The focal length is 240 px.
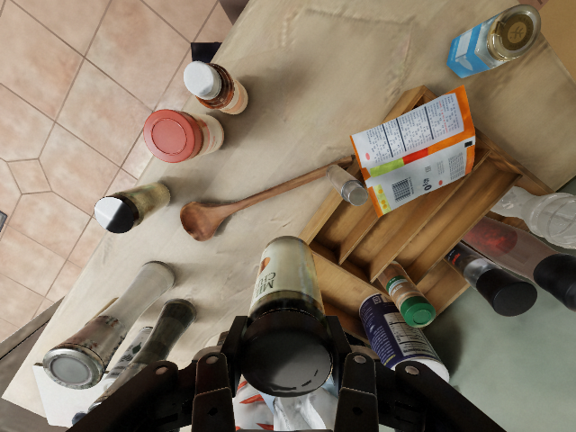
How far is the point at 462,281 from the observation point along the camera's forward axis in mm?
399

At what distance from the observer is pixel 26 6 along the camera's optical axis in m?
1.072

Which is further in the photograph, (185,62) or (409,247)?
(185,62)

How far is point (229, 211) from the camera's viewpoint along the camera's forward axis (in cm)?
39.4

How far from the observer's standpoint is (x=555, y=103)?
0.349 meters

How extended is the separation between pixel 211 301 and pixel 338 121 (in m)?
0.396

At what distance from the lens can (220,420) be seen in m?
0.068

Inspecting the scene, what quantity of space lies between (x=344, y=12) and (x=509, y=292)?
40.6 cm

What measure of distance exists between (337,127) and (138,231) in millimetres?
377

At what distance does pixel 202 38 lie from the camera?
1.105 metres

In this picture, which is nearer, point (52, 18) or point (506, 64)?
point (506, 64)

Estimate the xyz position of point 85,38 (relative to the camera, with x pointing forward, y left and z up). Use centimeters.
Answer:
(110.9, 92.6, 81.5)

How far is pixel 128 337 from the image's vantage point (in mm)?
503

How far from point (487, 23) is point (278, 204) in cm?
33.5

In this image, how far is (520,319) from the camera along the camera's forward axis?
332 millimetres

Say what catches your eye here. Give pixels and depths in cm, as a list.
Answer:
- tall salt grinder (92,350): 27.3 cm
- spice jar (295,275): 15.6 cm
- tall clear grinder (504,250): 31.4 cm
- slim metallic grinder (340,181): 27.3 cm
- food packet (433,133): 28.8 cm
- black capped container (501,295): 29.0 cm

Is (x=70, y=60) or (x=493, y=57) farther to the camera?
(x=70, y=60)

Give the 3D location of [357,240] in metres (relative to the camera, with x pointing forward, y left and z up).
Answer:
(0.371, -0.107, -0.038)
